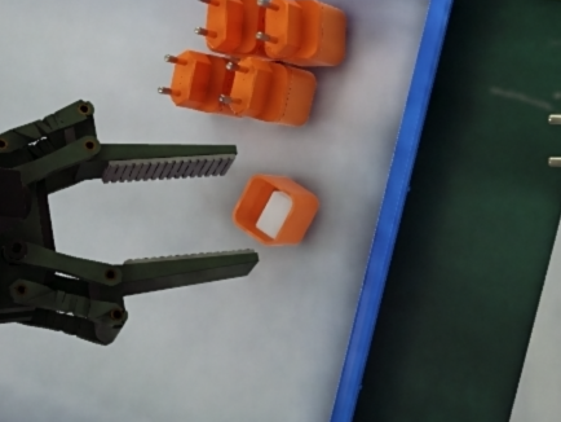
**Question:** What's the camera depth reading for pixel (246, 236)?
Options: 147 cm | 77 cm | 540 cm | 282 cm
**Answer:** 77 cm

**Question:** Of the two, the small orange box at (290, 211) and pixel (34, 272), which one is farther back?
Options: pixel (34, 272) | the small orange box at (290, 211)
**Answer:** the small orange box at (290, 211)

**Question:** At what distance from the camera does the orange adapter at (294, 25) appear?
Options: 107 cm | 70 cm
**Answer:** 70 cm

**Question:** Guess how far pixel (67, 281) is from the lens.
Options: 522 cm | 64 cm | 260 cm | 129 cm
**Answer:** 64 cm

